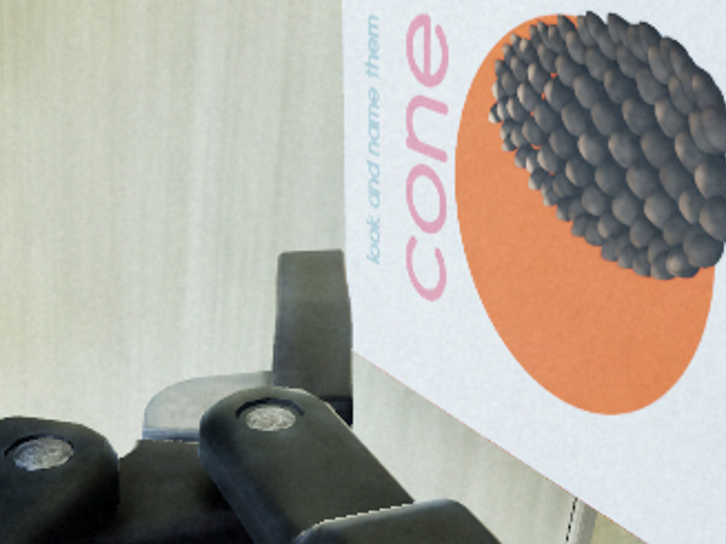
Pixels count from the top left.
The distance from the camera to the white book seen at (x=558, y=54) comes out to 21.0 cm.
Of the point at (x=489, y=103) and the point at (x=283, y=76), the one sitting further away is the point at (x=283, y=76).
From the viewpoint of this photo, the point at (x=689, y=227) is 19.3 cm away.
The camera depth at the point at (x=249, y=400) is 12.4 cm.
